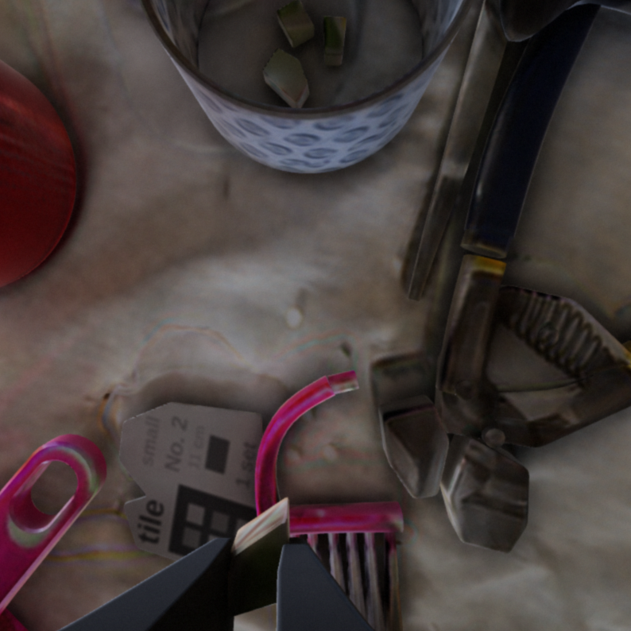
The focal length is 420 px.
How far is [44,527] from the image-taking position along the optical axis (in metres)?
0.130

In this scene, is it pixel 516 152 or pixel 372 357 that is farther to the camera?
pixel 372 357

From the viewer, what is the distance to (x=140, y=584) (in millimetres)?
41

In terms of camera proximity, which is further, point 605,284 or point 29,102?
point 605,284

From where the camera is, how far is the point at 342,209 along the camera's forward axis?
153 mm

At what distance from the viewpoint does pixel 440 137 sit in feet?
0.500

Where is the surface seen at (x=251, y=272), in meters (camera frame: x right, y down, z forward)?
(-0.024, -0.016, 0.154)

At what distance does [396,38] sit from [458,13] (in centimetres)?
5.9

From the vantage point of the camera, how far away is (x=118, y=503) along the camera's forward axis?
0.544ft

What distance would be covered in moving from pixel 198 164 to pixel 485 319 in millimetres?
116

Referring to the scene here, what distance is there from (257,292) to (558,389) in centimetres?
10.9

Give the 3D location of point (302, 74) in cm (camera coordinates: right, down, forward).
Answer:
(-0.5, -8.1, 13.9)

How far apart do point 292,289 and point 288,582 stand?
12.0 cm

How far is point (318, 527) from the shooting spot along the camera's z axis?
0.148m

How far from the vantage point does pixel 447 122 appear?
151 millimetres

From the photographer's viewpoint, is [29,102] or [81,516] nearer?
[29,102]

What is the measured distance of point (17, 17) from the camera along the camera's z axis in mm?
149
